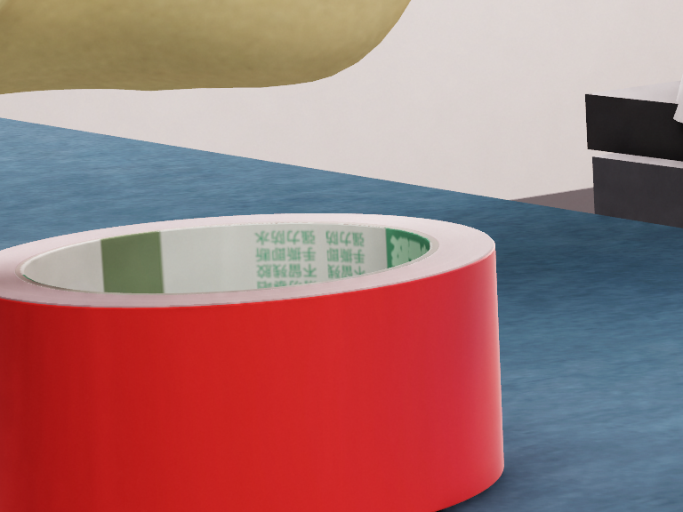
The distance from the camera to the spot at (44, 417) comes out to 64 centimetres.
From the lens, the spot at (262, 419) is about 62 centimetres away.
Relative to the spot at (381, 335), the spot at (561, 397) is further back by 11 centimetres.
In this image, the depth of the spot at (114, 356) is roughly 63 centimetres.
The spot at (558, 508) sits 64 centimetres from the camera.
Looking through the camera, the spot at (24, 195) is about 110 centimetres away.
